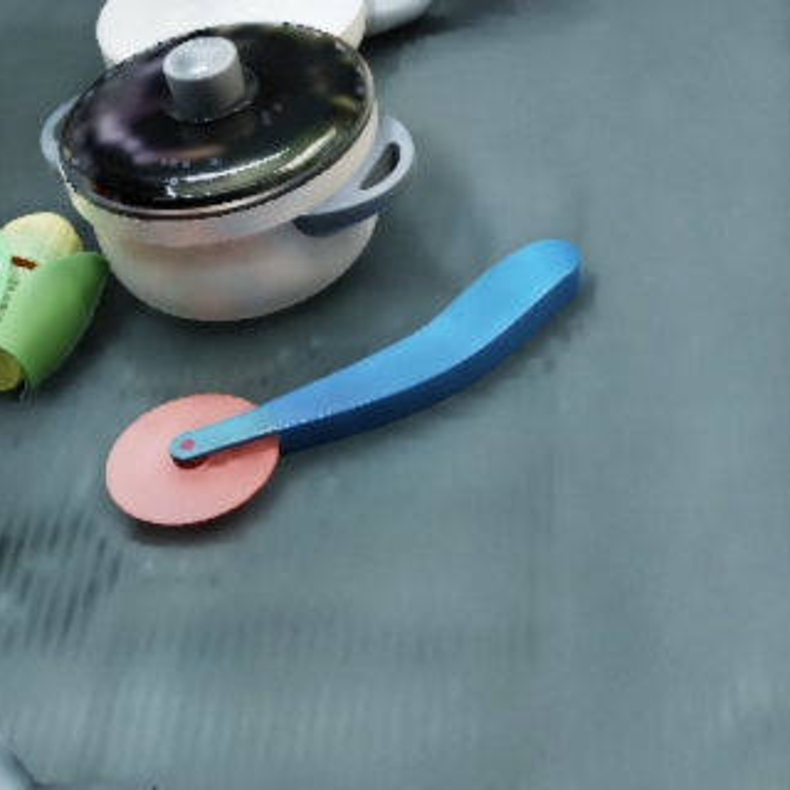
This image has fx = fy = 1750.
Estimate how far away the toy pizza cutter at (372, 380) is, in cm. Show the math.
True size ~ 17.7 cm
Opposite edges: (111, 495), (580, 290)
Size in the image = sqrt((580 - 111)**2 + (495 - 290)**2) = 512 px
Depth = focal length * true size / size in the image = 1750 * 17.7 / 512 = 60.5 cm
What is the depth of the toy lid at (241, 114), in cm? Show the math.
True size ~ 11.5 cm
Opposite edges: (59, 160), (372, 82)
Size in the image = sqrt((372 - 59)**2 + (160 - 82)**2) = 323 px
Depth = focal length * true size / size in the image = 1750 * 11.5 / 323 = 62.3 cm
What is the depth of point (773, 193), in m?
0.634
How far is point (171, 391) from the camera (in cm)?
62.1
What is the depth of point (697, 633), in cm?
50.4
